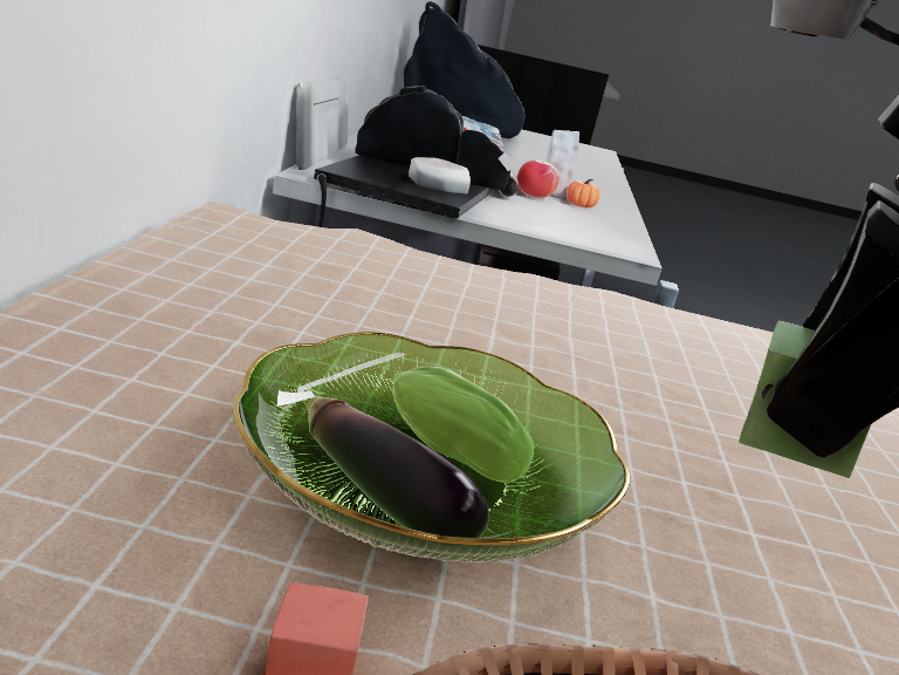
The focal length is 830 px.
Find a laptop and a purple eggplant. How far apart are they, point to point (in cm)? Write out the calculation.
Laptop: at (371, 171), depth: about 132.8 cm
Purple eggplant: at (454, 502), depth: about 43.0 cm
Gap across the image: about 37.3 cm
Depth gap = 132.8 - 43.0 = 89.8 cm
Distance = sqrt(gap across the image^2 + depth gap^2) = sqrt(37.3^2 + 89.8^2) = 97.2 cm
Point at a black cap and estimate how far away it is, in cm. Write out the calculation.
Position in the image: (434, 118)
Opposite edges: (367, 113), (500, 149)
Span in pixels = sqrt((500 - 367)^2 + (149 - 113)^2) = 138 px
Real span: about 23.6 cm
Depth = focal length * real span / span in pixels = 830 * 23.6 / 138 = 141.9 cm
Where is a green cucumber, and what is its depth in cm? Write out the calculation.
Position in the image: (493, 441)
Opposite edges: (442, 454), (480, 388)
Span in pixels = sqrt((480 - 442)^2 + (454 - 388)^2) = 76 px
Real span: about 4.9 cm
Depth = focal length * real span / span in pixels = 830 * 4.9 / 76 = 53.5 cm
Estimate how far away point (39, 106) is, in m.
0.641
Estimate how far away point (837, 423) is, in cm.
25.3
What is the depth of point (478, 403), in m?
0.512
